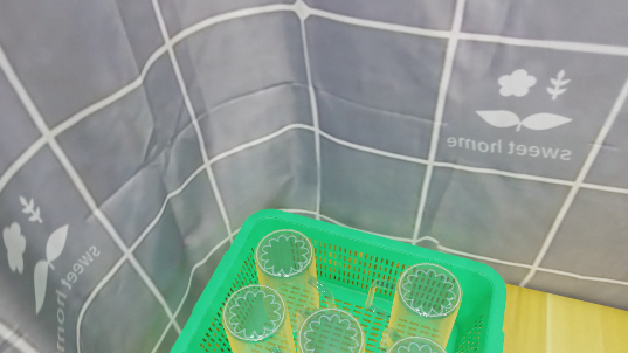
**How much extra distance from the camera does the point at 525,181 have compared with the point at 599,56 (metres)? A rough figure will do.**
About 0.12 meters.

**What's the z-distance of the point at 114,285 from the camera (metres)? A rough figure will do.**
About 0.50 meters.

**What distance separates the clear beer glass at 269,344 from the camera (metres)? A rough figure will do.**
Looks like 0.52 meters.

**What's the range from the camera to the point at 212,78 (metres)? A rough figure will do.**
0.54 meters.

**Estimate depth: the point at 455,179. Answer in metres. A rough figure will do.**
Depth: 0.59 meters.

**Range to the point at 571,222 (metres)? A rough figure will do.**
It's about 0.58 meters away.

